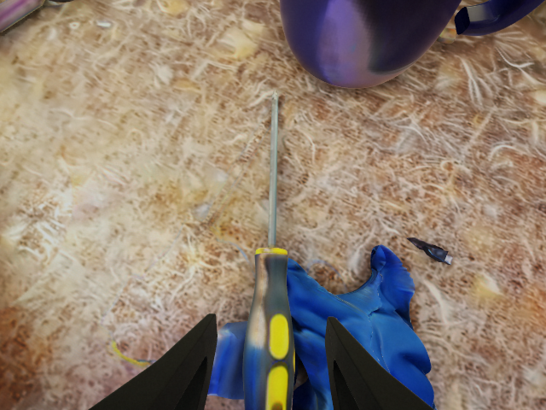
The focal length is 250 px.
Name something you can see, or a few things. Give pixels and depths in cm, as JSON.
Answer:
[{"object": "small black connector", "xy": [431, 251], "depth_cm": 19.6}]

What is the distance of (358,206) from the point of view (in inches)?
8.33

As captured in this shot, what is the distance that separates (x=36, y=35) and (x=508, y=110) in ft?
1.53

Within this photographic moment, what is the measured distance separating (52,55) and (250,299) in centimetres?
30.5

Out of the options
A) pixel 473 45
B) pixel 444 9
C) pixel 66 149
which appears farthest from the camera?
pixel 473 45

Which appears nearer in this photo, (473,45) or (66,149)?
(66,149)

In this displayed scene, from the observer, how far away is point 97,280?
20.0 centimetres

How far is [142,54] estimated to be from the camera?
0.25 m

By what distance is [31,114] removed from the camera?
0.764 ft

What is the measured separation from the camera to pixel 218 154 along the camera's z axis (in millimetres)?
223

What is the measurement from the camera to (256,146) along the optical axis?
0.22 metres

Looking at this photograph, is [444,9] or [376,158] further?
[376,158]

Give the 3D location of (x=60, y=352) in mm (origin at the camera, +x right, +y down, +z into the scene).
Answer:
(-162, 112, 189)

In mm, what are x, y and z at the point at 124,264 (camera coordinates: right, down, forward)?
(-121, 48, 203)

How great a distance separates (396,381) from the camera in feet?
0.20

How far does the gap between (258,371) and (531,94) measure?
0.33m

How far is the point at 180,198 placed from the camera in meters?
0.21

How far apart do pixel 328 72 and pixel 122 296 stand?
0.819ft
